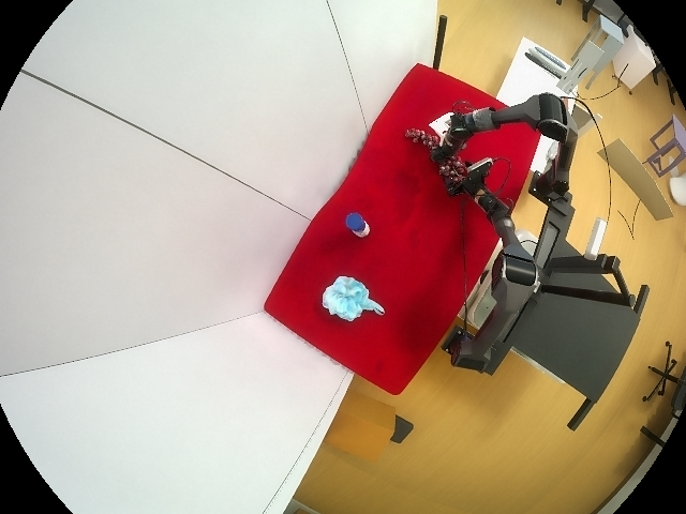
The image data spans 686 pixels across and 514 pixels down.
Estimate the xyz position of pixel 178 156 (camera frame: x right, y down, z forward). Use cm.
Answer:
(-25.0, -15.2, 31.4)

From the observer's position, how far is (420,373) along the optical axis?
1.510 metres

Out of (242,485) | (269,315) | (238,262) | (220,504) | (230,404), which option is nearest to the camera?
(220,504)

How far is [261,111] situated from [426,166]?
0.615m

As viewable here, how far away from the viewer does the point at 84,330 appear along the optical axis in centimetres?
26.1

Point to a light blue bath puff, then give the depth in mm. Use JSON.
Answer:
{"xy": [353, 297], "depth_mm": 754}

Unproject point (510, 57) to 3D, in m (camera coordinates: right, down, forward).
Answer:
(1.457, -1.737, 1.407)

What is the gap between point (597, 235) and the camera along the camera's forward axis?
1.010 ft

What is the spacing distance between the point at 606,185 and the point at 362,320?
2.211m

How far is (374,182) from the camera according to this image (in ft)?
2.856

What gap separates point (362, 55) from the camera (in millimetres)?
554

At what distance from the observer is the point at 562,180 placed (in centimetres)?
52.2

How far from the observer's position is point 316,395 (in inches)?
25.60

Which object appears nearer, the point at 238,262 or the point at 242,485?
the point at 242,485

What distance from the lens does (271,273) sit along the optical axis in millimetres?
864

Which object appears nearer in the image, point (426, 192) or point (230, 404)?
point (230, 404)

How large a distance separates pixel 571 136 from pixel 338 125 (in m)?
0.633

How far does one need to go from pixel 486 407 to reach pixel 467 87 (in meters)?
1.909
